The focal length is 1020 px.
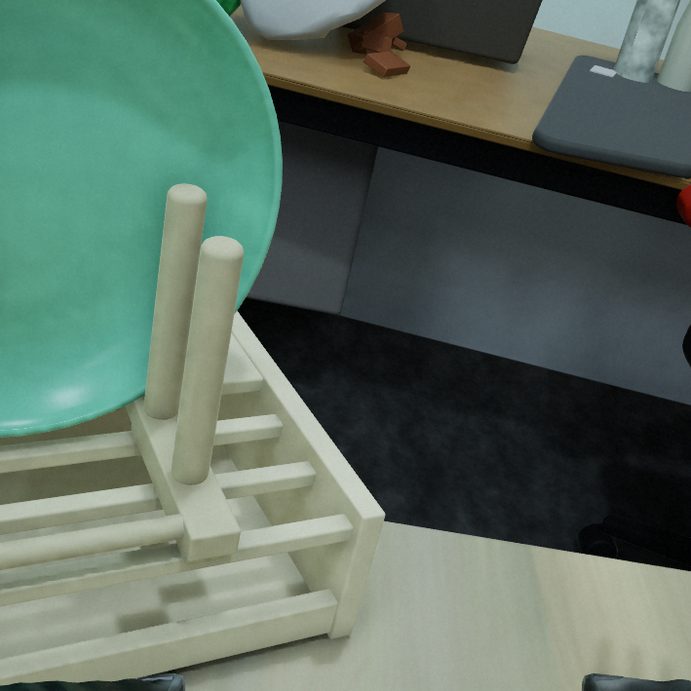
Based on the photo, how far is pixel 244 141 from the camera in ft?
0.831

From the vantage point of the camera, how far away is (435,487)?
1.784 m

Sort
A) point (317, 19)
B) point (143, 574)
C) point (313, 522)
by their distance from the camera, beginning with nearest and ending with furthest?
point (143, 574) → point (313, 522) → point (317, 19)

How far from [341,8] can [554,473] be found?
0.945m

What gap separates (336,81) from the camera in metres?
1.369

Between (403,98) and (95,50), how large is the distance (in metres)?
1.167

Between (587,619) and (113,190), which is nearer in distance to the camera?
(113,190)

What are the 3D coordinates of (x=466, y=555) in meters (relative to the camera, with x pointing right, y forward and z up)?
(0.039, 0.323, -0.067)

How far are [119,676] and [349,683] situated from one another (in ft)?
0.199

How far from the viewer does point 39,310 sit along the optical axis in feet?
0.848

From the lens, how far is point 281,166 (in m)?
0.252

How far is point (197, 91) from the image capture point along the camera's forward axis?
0.810 ft

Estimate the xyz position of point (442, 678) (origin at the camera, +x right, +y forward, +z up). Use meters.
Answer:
(0.027, 0.276, -0.092)

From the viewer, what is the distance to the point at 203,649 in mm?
258

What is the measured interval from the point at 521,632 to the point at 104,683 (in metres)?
0.197

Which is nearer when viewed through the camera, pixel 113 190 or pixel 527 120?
pixel 113 190

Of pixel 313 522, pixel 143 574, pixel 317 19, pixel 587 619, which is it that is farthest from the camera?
pixel 317 19

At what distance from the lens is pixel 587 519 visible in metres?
1.791

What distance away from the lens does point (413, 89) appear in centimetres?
141.3

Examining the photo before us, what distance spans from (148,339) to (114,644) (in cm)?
7.9

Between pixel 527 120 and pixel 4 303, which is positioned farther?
pixel 527 120

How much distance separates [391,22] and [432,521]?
0.793 meters

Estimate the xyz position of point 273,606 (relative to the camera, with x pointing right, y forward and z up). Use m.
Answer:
(-0.019, 0.267, -0.069)
